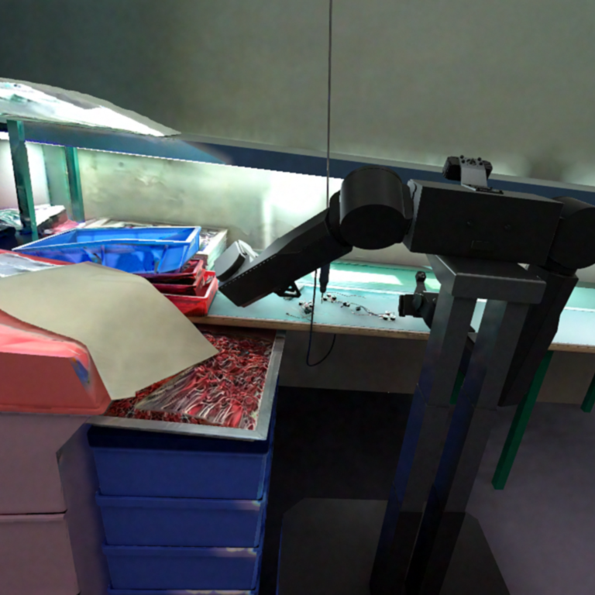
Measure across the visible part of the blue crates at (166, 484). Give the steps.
True span: about 38.0 cm
Opposite edges: (99, 484), (269, 484)
Span in the image = 269 - 99 = 170 px
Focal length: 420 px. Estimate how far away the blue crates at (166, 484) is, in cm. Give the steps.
Distance = focal length * true span / span in the image = 420 * 38.0 / 170 = 93.9 cm
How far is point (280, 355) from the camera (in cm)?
120.2
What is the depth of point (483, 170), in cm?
82.4
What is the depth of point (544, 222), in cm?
74.4
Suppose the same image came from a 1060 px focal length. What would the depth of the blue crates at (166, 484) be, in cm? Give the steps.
Distance = focal length * true span / span in the image = 1060 * 38.0 / 170 = 236.9 cm
